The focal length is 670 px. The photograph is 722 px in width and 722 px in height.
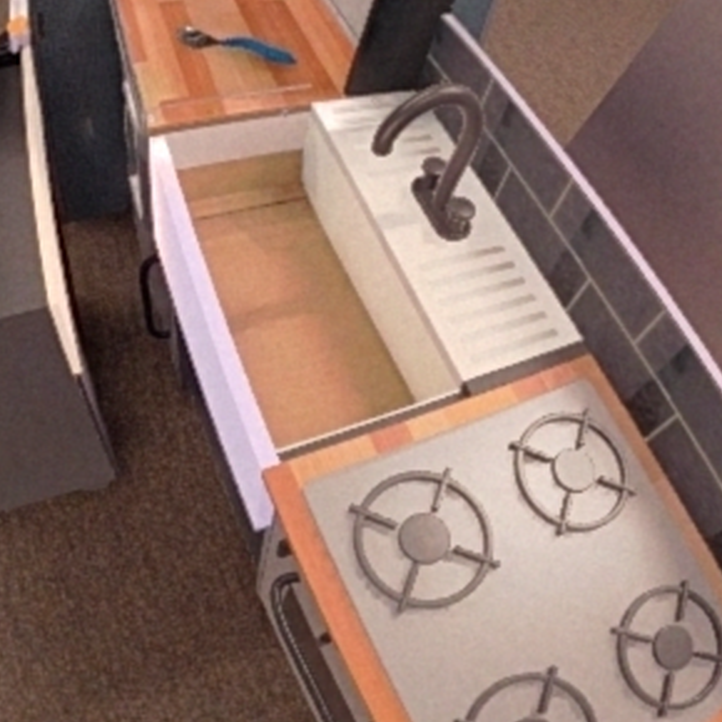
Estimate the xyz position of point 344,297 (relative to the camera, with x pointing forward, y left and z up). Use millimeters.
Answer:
(631, 15, 60)

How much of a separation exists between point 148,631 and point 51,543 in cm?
18.3

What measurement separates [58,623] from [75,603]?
0.04 metres

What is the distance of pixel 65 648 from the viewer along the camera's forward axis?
0.79m

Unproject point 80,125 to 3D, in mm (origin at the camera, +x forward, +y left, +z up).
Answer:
(974, 461, 368)

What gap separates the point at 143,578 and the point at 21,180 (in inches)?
21.89

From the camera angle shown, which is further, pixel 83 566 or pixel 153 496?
pixel 153 496

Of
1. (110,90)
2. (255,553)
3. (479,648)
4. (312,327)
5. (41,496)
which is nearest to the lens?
(479,648)

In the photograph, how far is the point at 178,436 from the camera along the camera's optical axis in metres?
0.98

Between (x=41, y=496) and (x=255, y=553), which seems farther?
(x=255, y=553)

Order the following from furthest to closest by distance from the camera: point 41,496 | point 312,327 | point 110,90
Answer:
point 110,90 > point 41,496 > point 312,327

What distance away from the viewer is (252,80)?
0.62m

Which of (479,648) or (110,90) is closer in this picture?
(479,648)

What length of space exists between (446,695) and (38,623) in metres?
0.67

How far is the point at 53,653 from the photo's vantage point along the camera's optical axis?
786 millimetres

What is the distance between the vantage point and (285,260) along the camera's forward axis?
64.5 centimetres

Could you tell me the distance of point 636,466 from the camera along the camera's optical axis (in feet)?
1.56

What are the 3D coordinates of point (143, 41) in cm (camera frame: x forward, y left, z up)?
(62.4, 23.7, 32.9)

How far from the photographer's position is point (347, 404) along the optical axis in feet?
1.87

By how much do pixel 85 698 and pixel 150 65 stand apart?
0.77 m

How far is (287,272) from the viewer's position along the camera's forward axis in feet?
2.09

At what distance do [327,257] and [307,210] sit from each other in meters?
0.07

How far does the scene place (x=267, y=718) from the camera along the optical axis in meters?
0.80
